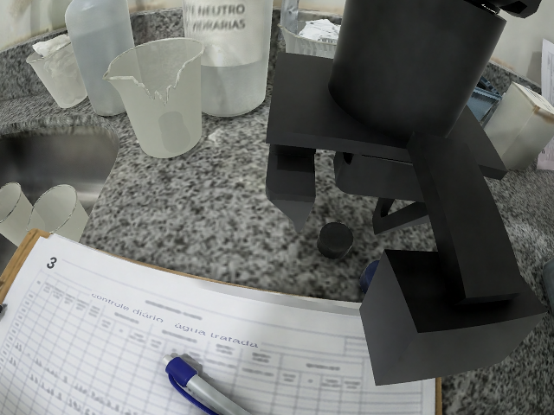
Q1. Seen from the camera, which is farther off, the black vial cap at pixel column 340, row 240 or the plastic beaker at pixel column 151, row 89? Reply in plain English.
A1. Between the plastic beaker at pixel column 151, row 89 and the black vial cap at pixel column 340, row 240, the one that lies farther from the camera is the plastic beaker.

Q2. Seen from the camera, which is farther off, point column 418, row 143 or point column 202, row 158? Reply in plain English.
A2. Between point column 202, row 158 and point column 418, row 143, the one that lies farther from the camera is point column 202, row 158.

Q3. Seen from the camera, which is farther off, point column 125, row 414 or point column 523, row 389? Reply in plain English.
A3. Between point column 523, row 389 and point column 125, row 414, the one that lies farther from the camera is point column 523, row 389.

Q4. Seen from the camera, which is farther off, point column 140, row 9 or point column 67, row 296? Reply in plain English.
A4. Between point column 67, row 296 and point column 140, row 9, the one that lies farther from the camera is point column 140, row 9.

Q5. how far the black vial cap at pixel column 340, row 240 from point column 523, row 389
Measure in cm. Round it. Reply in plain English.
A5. The estimated distance from point column 523, row 389 to the black vial cap at pixel column 340, row 240 is 21 centimeters.

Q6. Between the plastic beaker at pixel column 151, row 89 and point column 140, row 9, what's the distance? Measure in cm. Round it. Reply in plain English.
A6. The direct distance between the plastic beaker at pixel column 151, row 89 and point column 140, row 9 works out to 15 centimeters.

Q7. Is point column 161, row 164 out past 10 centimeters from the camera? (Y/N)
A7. Y

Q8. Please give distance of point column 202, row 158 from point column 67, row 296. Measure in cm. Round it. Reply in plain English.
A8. Taking depth into account, point column 202, row 158 and point column 67, row 296 are 16 centimeters apart.

